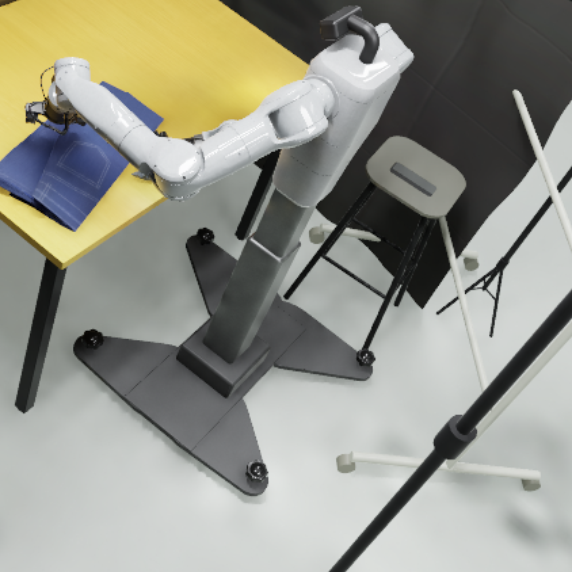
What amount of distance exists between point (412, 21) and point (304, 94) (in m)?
1.235

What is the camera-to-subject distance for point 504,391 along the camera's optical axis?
3.055 feet

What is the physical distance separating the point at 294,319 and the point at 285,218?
0.805 m

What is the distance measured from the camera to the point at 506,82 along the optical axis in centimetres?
288.2

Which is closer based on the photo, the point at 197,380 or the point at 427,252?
the point at 197,380

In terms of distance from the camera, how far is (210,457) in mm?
2696

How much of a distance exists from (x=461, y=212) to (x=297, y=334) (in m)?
0.712

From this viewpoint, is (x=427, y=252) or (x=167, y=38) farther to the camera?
(x=427, y=252)

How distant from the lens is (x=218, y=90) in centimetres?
268.2

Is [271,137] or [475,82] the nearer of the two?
[271,137]

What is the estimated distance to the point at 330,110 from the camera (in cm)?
203.6

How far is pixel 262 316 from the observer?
274.1cm

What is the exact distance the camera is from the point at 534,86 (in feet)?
9.248

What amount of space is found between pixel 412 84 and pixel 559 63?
0.537 m

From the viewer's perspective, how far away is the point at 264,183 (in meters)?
3.171

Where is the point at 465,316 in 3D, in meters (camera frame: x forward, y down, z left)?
(2.957, 0.098, -0.577)

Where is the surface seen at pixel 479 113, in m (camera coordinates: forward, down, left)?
(2.993, -0.565, -0.632)
